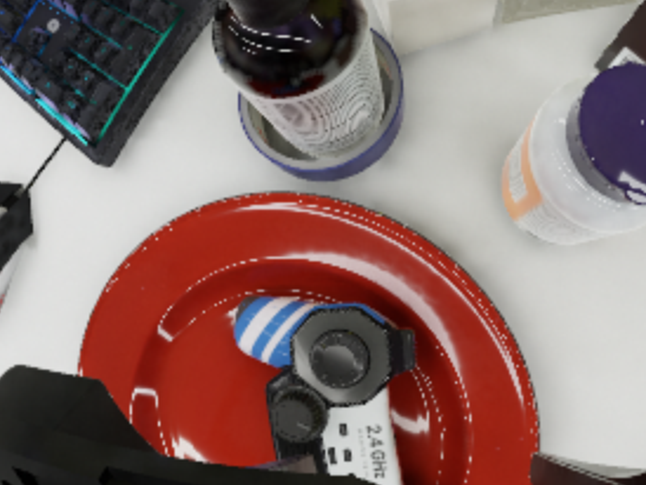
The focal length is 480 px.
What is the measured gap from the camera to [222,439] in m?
0.255

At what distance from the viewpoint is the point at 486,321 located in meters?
0.214

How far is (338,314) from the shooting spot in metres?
0.211

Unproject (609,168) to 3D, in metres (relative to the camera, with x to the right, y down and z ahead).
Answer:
(0.086, -0.023, 0.126)

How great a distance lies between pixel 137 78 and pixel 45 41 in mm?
102

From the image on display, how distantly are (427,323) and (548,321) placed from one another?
0.065 m

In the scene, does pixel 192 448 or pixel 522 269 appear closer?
pixel 522 269

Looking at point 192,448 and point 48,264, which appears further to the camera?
point 48,264

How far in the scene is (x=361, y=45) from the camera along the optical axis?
0.163 meters

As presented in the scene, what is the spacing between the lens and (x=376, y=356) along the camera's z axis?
207 millimetres

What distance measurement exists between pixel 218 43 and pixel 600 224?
15.1 centimetres

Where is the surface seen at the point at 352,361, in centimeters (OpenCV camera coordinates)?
(1.2, 5.2, 20.7)

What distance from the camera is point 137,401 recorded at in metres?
0.261

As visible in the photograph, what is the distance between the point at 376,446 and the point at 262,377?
7.6 centimetres

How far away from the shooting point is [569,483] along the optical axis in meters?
0.100

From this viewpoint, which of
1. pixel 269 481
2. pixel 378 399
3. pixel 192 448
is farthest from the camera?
pixel 192 448

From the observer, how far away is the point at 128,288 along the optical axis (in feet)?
0.839
